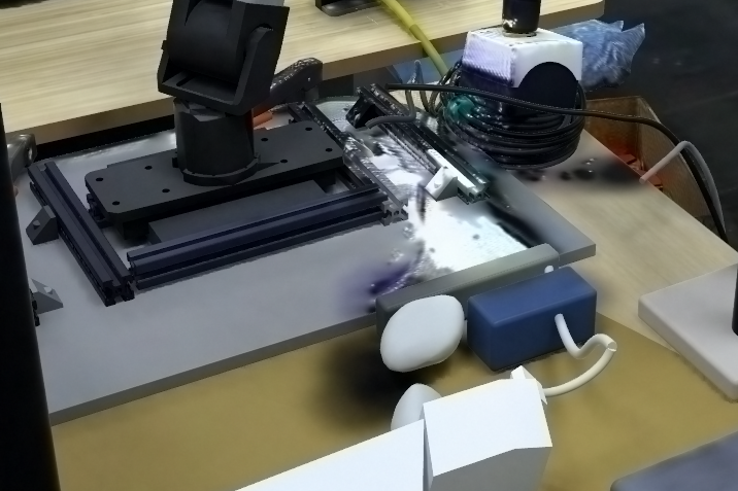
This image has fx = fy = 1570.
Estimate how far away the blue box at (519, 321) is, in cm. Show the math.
Actual span ≈ 9.9 cm
Opposite edges: (466, 339), (596, 298)
Apparent span = √((596 - 466)² + (339 - 298)²) = 136 px
Depth = focal length × actual span / apparent span = 1570 × 9.9 / 136 = 114.3 cm
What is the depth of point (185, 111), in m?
1.216
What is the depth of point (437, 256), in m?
1.229
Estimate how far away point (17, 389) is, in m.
0.816
